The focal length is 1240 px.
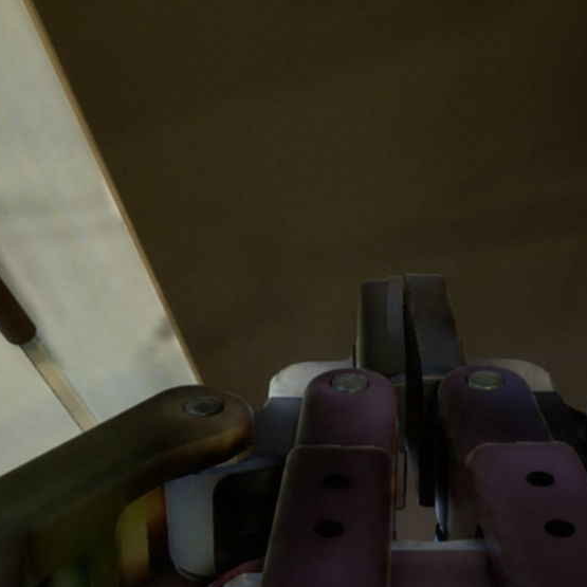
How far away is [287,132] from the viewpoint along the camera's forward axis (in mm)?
482

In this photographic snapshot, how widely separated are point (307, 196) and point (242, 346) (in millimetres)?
142

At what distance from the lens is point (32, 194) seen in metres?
0.453

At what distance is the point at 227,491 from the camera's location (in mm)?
152

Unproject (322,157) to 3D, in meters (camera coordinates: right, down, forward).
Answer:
(0.012, -0.056, 0.505)

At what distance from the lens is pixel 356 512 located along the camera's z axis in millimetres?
125

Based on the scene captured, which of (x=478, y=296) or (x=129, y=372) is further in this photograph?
(x=478, y=296)

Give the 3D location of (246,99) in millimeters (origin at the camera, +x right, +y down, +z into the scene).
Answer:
(-17, -71, 455)

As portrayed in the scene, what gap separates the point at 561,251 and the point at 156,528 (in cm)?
52.0

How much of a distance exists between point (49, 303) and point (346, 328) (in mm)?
186

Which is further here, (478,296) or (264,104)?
(478,296)

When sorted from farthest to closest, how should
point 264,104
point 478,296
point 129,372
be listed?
point 478,296 → point 129,372 → point 264,104

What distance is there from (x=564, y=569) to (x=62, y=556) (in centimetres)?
5.4

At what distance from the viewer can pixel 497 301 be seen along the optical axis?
69.2 centimetres

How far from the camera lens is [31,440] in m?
0.684

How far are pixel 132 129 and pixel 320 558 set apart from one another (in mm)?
351

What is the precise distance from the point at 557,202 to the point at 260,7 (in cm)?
24.3

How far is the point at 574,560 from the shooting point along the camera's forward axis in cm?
11.6

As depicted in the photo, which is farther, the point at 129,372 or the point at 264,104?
the point at 129,372

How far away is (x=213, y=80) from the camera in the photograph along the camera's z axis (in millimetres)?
439

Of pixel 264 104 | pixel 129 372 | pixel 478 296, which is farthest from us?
pixel 478 296

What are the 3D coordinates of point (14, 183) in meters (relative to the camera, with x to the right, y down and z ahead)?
(-0.100, -0.039, 0.446)

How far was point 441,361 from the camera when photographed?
0.168 meters
